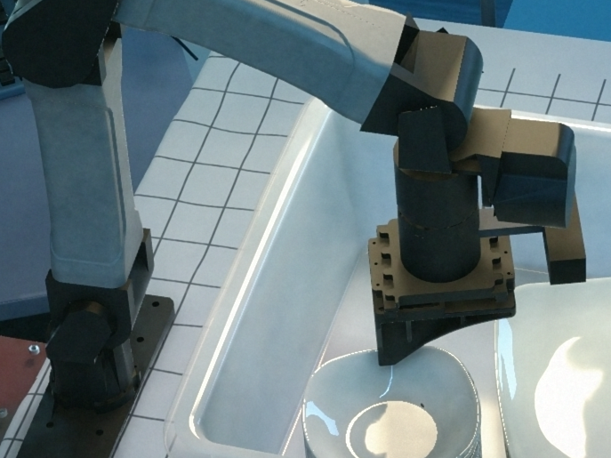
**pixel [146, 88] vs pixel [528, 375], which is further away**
pixel [146, 88]

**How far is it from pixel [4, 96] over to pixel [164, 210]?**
0.42 meters

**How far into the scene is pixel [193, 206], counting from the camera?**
2.09 meters

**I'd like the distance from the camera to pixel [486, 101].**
2.16 meters

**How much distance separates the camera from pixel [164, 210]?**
2.09 meters

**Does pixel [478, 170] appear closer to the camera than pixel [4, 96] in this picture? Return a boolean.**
true

